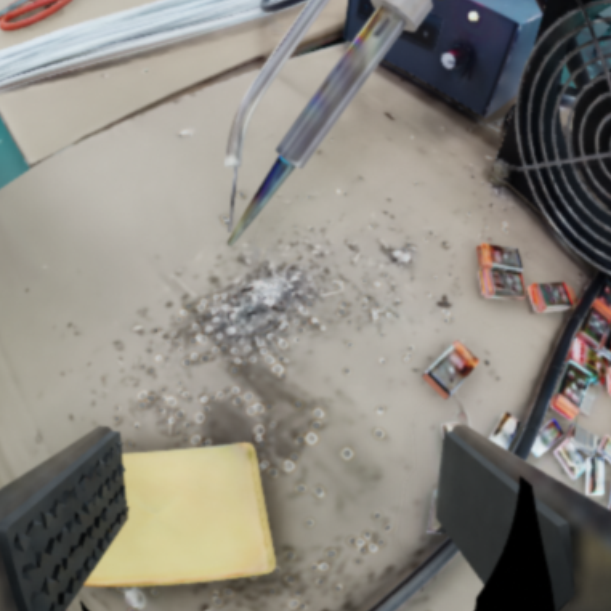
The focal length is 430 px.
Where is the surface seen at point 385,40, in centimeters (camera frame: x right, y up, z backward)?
(1.9, 5.9, -8.2)

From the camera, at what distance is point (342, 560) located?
11.3cm

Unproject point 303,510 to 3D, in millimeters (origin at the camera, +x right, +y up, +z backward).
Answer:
(0, -62, -120)

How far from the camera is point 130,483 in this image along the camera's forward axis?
0.112 m

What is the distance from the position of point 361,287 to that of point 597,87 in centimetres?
12.5

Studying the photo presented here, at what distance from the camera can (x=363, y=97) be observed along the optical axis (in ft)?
0.728

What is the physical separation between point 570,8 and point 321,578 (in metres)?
0.213

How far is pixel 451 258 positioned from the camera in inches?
6.70

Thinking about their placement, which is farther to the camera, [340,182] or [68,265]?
[340,182]

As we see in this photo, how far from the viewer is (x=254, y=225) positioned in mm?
166

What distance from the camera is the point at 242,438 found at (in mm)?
128

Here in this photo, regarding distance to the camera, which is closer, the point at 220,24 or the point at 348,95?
the point at 348,95

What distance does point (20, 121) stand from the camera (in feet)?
0.601

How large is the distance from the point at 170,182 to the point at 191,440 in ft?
0.352

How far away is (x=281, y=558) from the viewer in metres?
0.112

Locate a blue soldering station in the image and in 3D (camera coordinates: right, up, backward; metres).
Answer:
(441, 12), at (0.078, 0.156, -0.187)

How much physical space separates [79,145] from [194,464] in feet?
0.515

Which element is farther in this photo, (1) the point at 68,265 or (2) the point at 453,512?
(1) the point at 68,265
